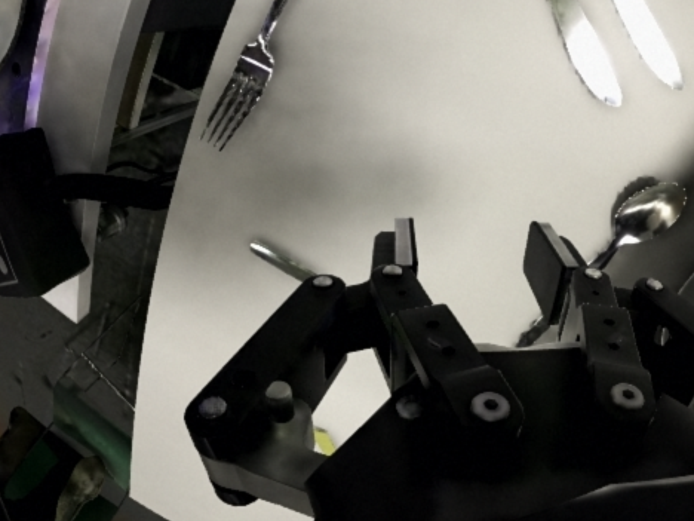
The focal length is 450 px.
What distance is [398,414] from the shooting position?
79 millimetres

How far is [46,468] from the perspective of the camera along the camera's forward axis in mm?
1171

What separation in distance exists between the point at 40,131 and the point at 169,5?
23.9 cm

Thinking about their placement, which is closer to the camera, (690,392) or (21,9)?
(690,392)

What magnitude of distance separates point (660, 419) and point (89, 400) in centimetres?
134.6

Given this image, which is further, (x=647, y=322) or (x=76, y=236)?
(x=76, y=236)

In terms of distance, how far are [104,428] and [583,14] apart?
1.394 meters

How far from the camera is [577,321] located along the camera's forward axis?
0.319 ft

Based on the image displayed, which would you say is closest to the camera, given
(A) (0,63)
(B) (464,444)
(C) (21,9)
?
(B) (464,444)

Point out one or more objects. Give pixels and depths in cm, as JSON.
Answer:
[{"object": "spoon", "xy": [632, 227], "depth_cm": 25.8}, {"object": "silver fork", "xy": [257, 58], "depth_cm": 26.5}, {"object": "silver knife", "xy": [657, 49], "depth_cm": 20.1}]

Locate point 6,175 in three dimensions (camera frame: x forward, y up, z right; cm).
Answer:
(28.0, 6.1, -27.1)

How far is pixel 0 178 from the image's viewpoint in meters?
0.275

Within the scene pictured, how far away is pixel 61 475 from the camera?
1.195 metres

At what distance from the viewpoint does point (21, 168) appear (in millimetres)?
287

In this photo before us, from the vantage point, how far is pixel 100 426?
1.117m

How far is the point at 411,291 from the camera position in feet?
0.365

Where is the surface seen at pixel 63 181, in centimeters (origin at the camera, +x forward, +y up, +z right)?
(30.4, 5.8, -22.7)

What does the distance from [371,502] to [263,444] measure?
2.6 centimetres
